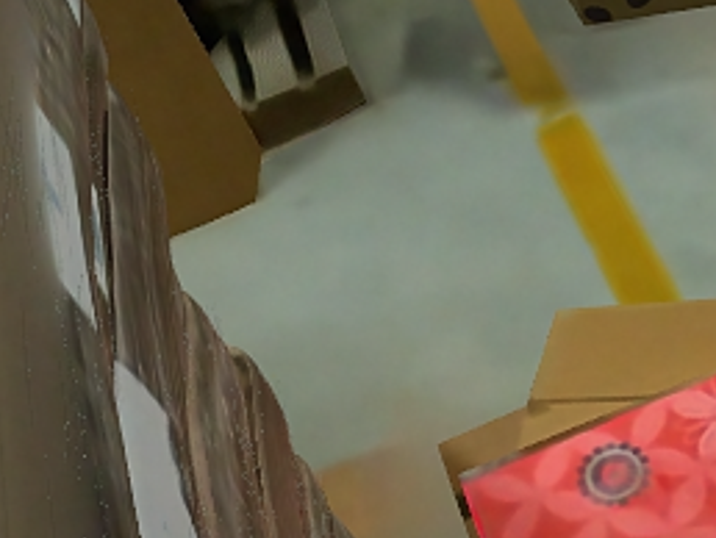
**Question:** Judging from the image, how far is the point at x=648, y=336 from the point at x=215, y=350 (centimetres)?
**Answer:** 82.6

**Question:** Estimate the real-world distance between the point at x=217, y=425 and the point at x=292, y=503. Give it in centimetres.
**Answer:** 13.3

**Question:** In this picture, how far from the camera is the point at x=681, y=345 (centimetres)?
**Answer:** 166.1

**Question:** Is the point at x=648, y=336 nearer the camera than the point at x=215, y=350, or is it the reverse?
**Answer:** point at x=215, y=350

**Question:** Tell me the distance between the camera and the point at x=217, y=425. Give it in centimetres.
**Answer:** 93.4

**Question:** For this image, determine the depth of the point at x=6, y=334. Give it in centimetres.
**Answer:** 41.4

